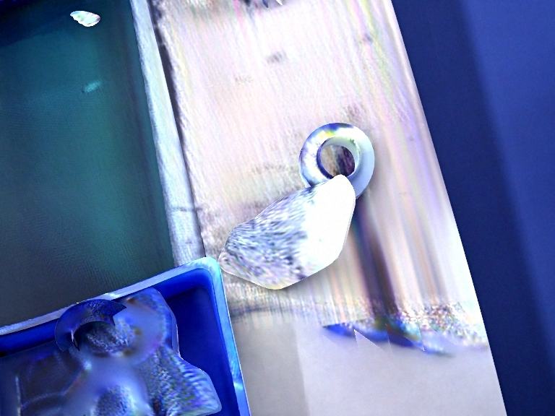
Is the point at [423, 355] further away from the camera than the point at [467, 110]? True or false?
False
Where along the depth axis is the point at [418, 29], counting from the camera (feet)?
12.0 feet
In this picture, how far from the camera is the dark blue broken ring at [75, 322] (feet)?
8.1 feet
What's the depth of the point at [40, 326] in this frame (feet)?
8.2 feet
Report the depth value at the point at [362, 183]. Give it in feet.
8.7 feet
What is the true 3D distance from the dark blue broken ring at [75, 322] to the point at [423, 355] (feet)?
1.9 feet
What distance is the point at [207, 40] from the camera at (feet)?
9.1 feet
